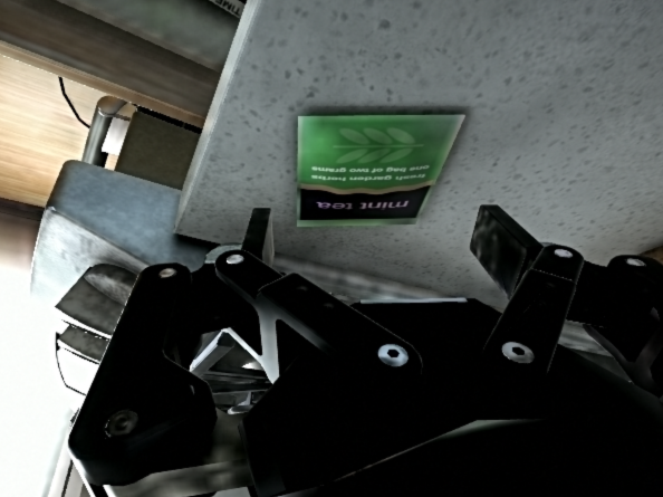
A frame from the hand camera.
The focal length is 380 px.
[request] How far must I push the gripper forward so the fingertips line up with the mint tea packet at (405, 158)? No need to be exact.
[reply] 1 centimeter.
[request] How far does the arm still need to advance before the fingertips are even with the surface at (275, 230)? No need to be exact.
[reply] 5 centimeters.
[request] The gripper should point straight at the surface at (275, 230). How far must it move in each in-plane direction? No need to be exact.
[reply] Left: 4 centimeters and down: 3 centimeters.
[request] Which horizontal and vertical shift centers the end effector on the mint tea packet? No need to be exact.
[reply] Right: 2 centimeters and up: 2 centimeters.
[request] You're looking through the wrist camera. How would you move to aim straight at the surface at (159, 38)? No need to be exact.
[reply] Left: 11 centimeters and up: 7 centimeters.
